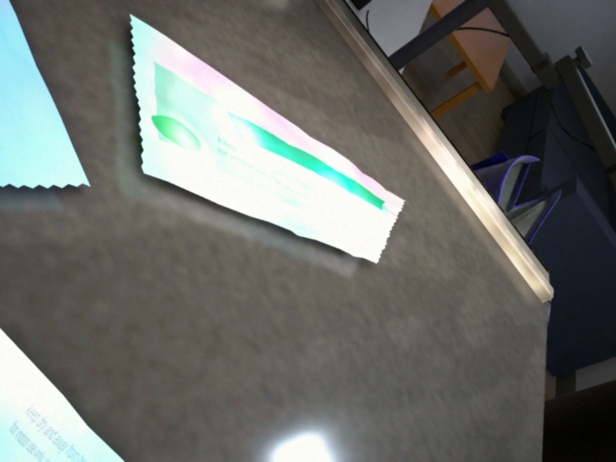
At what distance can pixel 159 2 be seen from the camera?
0.518ft

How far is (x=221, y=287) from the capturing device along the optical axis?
13.0cm

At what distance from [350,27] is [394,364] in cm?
12.6

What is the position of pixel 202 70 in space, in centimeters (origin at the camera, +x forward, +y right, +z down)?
(15.0, -2.4, -3.7)

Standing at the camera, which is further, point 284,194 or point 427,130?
point 427,130

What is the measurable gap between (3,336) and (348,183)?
0.355 feet

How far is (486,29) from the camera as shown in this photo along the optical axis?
91.1cm

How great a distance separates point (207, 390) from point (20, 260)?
0.039 m

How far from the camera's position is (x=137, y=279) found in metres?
0.116

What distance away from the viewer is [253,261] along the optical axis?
0.462ft

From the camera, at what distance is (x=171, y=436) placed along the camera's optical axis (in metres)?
0.106

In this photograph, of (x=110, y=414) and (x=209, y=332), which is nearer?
(x=110, y=414)

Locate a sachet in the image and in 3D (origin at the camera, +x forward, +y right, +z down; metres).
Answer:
(352, 213), at (0.174, 0.012, -0.005)

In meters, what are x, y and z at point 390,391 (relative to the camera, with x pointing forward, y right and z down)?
(0.157, 0.020, 0.039)

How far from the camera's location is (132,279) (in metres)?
0.115

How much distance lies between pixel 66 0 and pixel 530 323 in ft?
0.627

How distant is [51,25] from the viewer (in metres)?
0.128

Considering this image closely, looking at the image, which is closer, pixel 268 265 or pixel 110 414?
pixel 110 414
